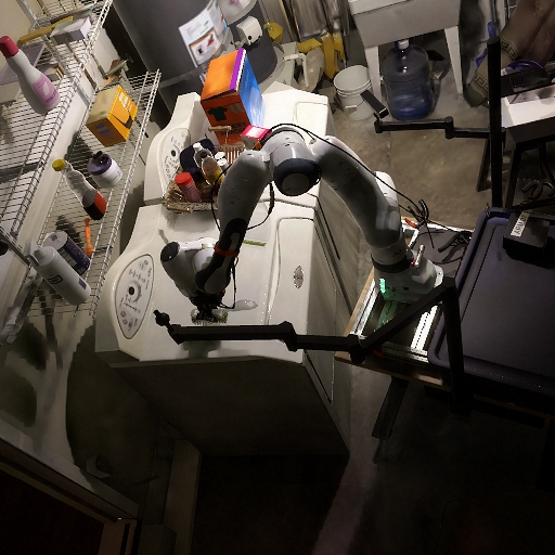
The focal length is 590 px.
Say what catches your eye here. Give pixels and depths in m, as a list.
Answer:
- white bottle [27, 74]: 1.718 m
- white jar [110, 176]: 2.086 m
- small black box [532, 242]: 1.704 m

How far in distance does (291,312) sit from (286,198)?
515mm

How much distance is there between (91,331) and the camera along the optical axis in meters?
2.35

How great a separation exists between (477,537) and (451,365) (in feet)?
3.54

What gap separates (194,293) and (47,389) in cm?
69.6

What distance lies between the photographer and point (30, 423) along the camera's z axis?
1944mm

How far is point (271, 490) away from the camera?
256.0 cm

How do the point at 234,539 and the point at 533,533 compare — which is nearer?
the point at 533,533

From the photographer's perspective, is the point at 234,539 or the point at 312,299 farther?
the point at 234,539

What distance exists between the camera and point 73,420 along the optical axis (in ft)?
7.09

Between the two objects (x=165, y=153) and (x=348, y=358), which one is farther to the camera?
(x=165, y=153)

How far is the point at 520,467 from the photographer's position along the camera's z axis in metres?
2.32

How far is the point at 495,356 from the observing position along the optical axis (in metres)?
1.59

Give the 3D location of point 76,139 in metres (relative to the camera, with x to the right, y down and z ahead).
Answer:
(-0.828, -0.569, 2.434)

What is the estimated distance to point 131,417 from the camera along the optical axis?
2.55 meters

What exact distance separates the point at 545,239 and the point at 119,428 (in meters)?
1.77

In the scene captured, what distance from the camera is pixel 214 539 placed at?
2.51 m

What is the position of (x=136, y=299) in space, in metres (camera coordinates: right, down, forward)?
(-0.501, 0.079, 2.093)
